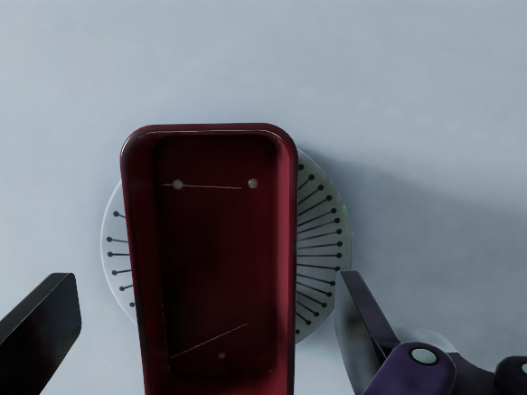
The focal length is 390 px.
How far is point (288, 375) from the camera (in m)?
0.13
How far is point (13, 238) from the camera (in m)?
0.20
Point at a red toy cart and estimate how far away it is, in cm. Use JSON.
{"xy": [227, 243], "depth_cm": 13.6}
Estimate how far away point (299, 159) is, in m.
0.15
